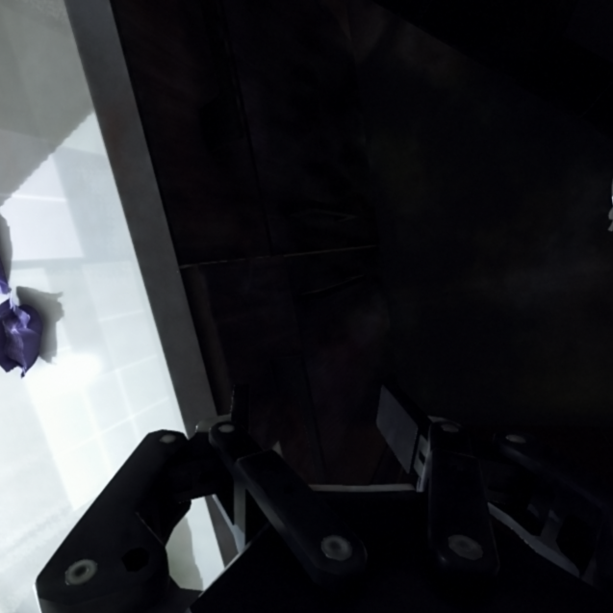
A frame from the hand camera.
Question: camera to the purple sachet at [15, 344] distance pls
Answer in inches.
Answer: approx. 11.1 in

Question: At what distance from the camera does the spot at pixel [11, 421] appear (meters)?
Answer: approx. 0.340 m

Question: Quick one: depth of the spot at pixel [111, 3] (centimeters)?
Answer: approx. 26.8 cm

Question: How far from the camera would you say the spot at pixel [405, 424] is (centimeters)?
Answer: approx. 14.0 cm

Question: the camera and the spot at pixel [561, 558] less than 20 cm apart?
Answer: yep

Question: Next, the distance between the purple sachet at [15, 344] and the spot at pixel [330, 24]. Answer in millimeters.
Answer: approx. 751 mm

